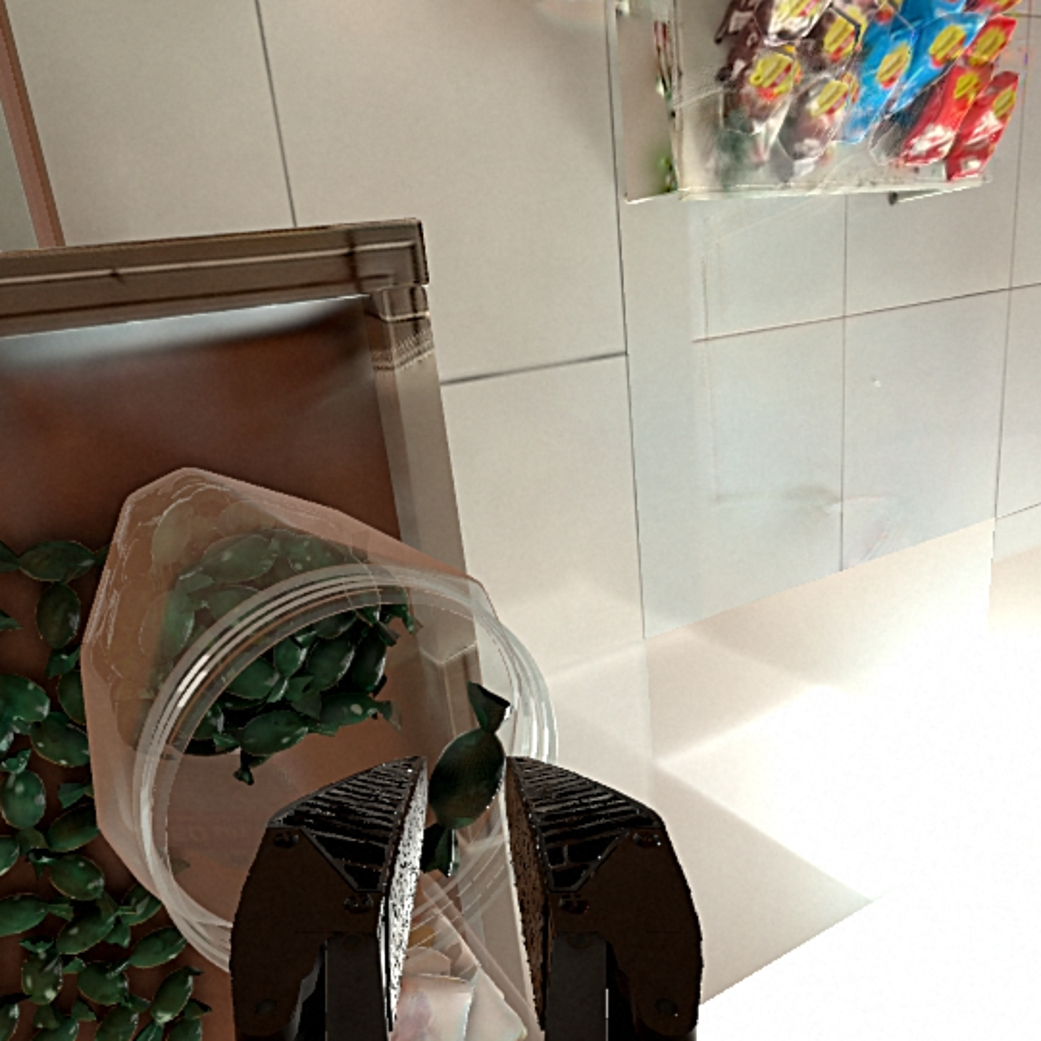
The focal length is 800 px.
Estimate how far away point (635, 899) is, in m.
0.13
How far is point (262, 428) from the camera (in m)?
0.37
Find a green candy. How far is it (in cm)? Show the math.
Pixel: (474, 762)
Endpoints: (433, 869), (497, 694)
Size in pixels = √((497 - 433)² + (869 - 694)²) = 186 px
True size ≈ 4.6 cm
Distance = focal length · true size / size in pixels = 800 · 4.6 / 186 = 19.8 cm
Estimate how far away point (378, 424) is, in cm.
39.1
